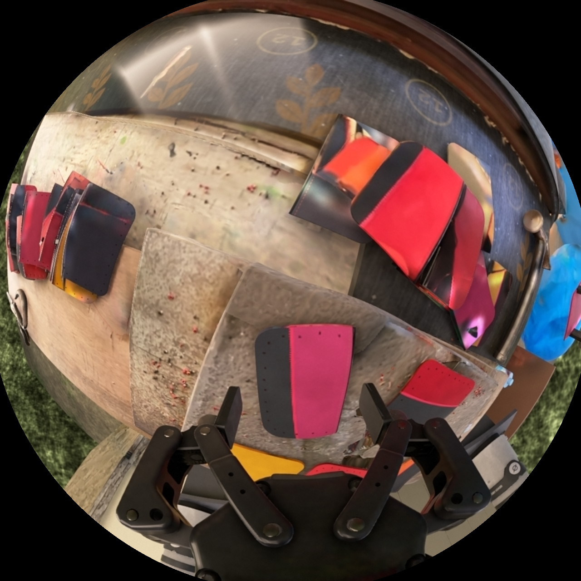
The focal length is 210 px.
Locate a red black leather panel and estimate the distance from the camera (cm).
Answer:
[407,222], 12.5 cm

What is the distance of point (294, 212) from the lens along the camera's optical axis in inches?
5.95

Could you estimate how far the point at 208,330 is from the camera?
0.170m

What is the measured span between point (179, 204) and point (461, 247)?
268 millimetres

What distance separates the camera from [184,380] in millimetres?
183

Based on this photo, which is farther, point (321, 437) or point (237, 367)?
point (321, 437)

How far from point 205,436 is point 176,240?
0.146 m

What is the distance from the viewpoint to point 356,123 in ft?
0.461

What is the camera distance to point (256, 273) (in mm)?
133

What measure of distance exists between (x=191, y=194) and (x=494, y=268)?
1.181 feet

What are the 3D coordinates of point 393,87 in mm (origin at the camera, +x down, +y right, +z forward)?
(-224, 114, 130)

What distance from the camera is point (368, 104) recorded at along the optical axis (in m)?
0.139

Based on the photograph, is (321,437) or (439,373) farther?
(321,437)

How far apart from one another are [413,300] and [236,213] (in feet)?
0.631

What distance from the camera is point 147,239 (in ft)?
0.495

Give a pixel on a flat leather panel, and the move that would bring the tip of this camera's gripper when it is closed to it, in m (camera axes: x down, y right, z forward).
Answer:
(312,376), offset (-0.006, 0.009, 0.008)

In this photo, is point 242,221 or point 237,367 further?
point 242,221

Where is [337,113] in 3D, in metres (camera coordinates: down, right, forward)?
(-0.167, 0.044, 0.143)

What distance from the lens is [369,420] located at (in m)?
0.102
